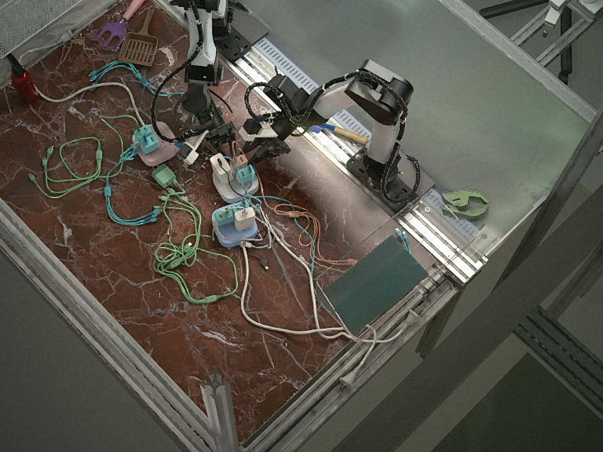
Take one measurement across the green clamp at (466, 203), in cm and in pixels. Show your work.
Actual span ≈ 11.1 cm
Edge pixels: (442, 199), (486, 208)
Span in pixels = √((486 - 442)² + (208 - 199)²) = 45 px
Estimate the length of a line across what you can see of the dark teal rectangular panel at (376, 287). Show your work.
Actual span ≈ 11.2 cm
Edge pixels: (357, 262), (391, 305)
Span in pixels = √((391 - 357)² + (305 - 262)²) = 55 px
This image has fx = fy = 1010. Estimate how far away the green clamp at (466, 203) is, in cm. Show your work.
Distance from the camera = focal length × actual span / span in pixels = 1010 × 11.1 / 45 = 249.1 cm
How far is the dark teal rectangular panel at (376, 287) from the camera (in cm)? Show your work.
Distance from the camera = focal length × actual span / span in pixels = 1010 × 11.2 / 55 = 205.7 cm
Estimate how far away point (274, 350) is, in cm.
235.6
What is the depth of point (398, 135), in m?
2.297
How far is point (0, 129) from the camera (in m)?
2.567
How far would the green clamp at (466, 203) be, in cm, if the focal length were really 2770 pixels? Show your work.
Distance from the camera = focal length × actual span / span in pixels = 2770 × 11.1 / 45 = 683.3 cm
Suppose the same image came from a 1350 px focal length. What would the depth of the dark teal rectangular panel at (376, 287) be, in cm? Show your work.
Distance from the camera = focal length × actual span / span in pixels = 1350 × 11.2 / 55 = 274.9 cm
